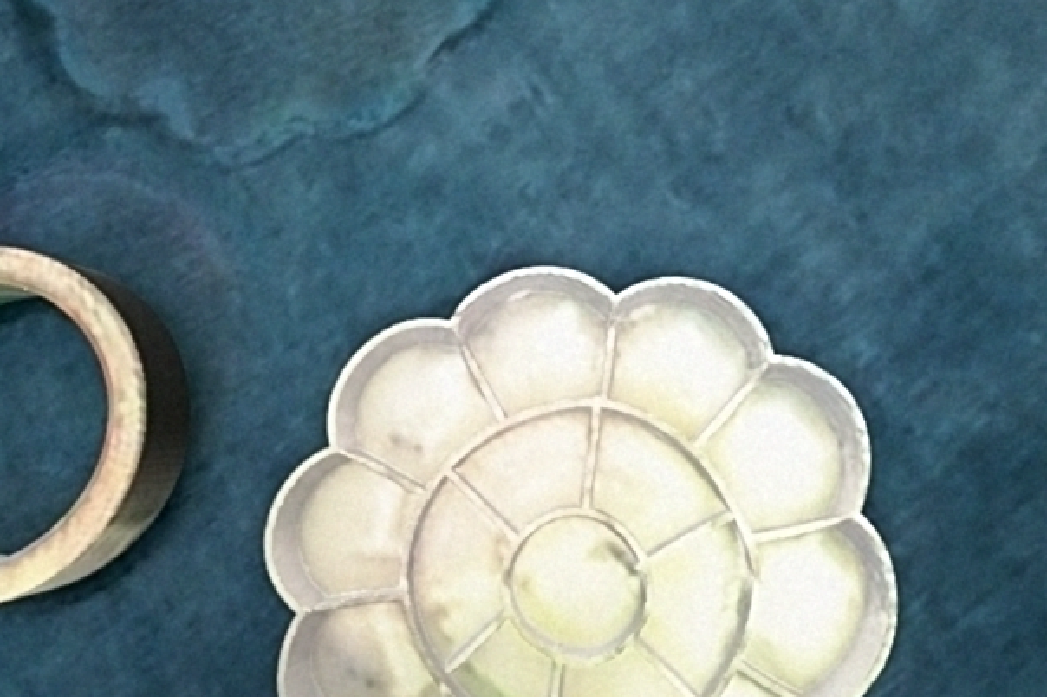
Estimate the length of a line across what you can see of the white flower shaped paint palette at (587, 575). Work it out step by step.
Real size ≈ 16.7 cm
Endpoints: (284, 600), (885, 551)
Apparent size = √((885 - 284)² + (600 - 551)²) = 603 px
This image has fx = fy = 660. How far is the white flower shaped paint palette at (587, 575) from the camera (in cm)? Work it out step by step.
Distance = focal length · real size / apparent size = 660 · 16.7 / 603 = 18.3 cm
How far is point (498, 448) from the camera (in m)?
0.194
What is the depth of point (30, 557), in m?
0.173
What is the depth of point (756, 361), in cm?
19.2
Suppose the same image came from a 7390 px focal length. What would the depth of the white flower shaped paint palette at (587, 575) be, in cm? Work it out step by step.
Distance = focal length · real size / apparent size = 7390 · 16.7 / 603 = 204.7 cm
